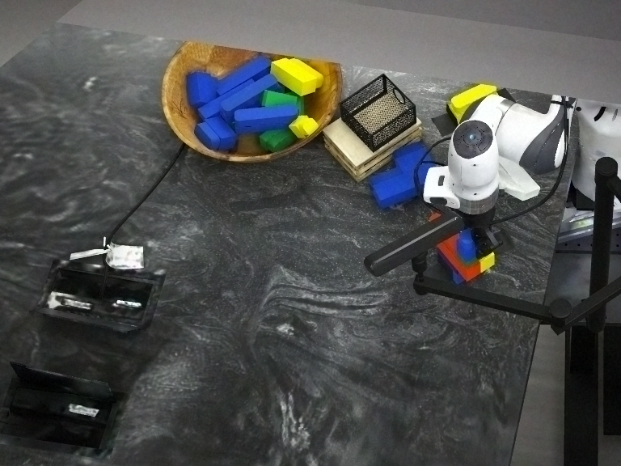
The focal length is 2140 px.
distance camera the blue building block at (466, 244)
approx. 386 centimeters

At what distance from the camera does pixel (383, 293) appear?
approx. 403 centimeters

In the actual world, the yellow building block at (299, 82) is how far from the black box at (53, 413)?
approx. 81 centimeters

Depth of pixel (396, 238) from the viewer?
approx. 409 centimeters

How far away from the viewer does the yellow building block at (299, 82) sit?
approx. 420 centimeters

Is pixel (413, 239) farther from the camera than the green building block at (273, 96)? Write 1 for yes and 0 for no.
0

